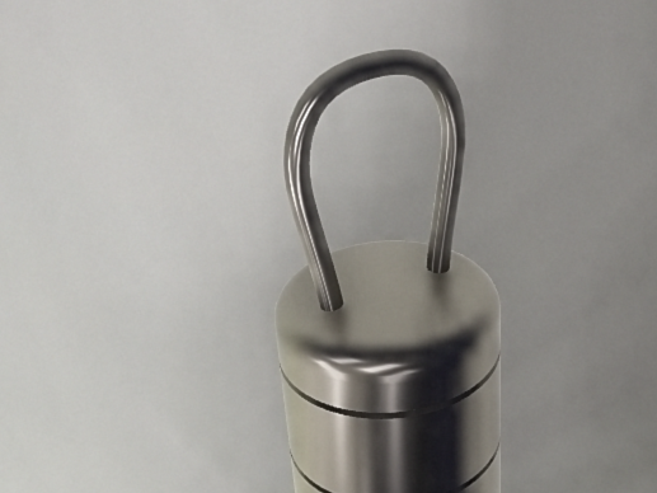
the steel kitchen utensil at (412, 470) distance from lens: 3 inches.
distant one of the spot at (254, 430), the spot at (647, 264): The spot at (254, 430).
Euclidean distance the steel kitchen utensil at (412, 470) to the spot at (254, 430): 4 inches.
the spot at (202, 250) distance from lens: 6 inches.
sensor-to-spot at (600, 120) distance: 5 inches.
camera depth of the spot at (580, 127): 5 inches.
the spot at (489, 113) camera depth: 5 inches.
